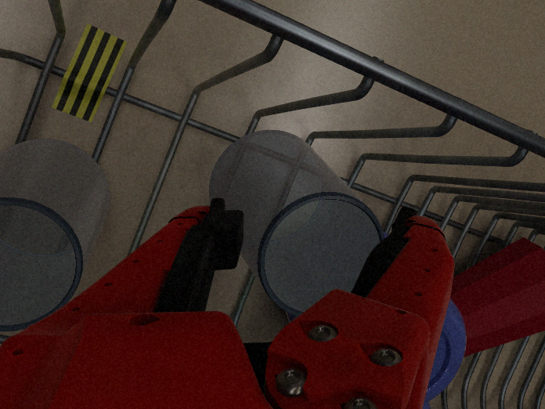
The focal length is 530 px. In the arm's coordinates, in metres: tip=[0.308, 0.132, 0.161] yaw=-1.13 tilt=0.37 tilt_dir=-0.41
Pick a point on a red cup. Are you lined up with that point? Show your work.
Red cup: at (517, 272)
Spot straight below the gripper: (246, 168)
Error right in the image ~ 0.111 m
Error up in the image ~ -0.046 m
Image right, in the arm's axes = (cos(yaw), sin(yaw)) = (cos(-1.13), sin(-1.13)) = (0.427, -0.904)
Image up, in the arm's axes = (-sin(yaw), cos(yaw)) = (0.904, 0.427)
Move = error right * image right + error up * image up = 0.111 * (0.427, -0.904) + (-0.046) * (0.904, 0.427) = (0.006, -0.120) m
Target = tip + move = (0.308, 0.132) + (0.006, -0.120) = (0.314, 0.012) m
Length of the move = sqrt(0.006**2 + (-0.120)**2) = 0.120 m
Lined up (within 0.02 m)? 0.120 >= 0.02, so no
